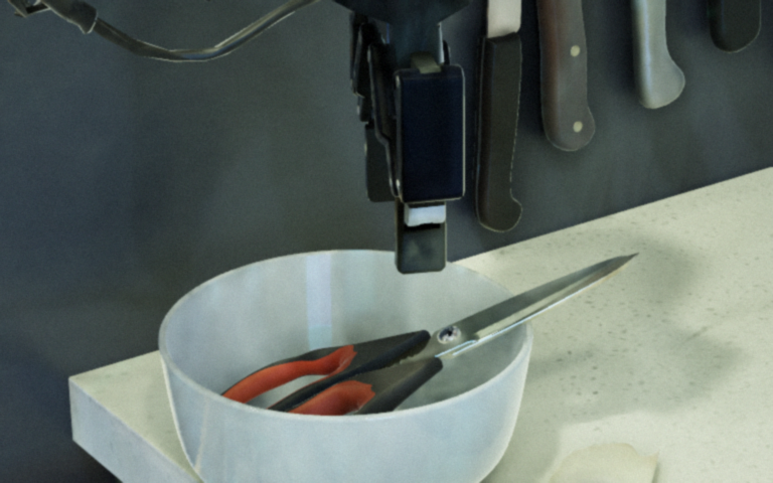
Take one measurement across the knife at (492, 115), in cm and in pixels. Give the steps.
Actual span ≈ 2.3 cm
Edge pixels: (475, 115), (518, 115)
Span in pixels = 518 − 475 = 43 px
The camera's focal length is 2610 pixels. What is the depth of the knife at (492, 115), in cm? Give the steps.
Depth = focal length × actual span ÷ span in pixels = 2610 × 2.3 ÷ 43 = 139.6 cm
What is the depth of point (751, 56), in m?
1.530
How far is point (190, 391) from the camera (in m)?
1.172
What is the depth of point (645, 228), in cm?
148.5
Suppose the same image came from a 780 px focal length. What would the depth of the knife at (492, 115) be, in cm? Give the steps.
Depth = focal length × actual span ÷ span in pixels = 780 × 2.3 ÷ 43 = 41.7 cm
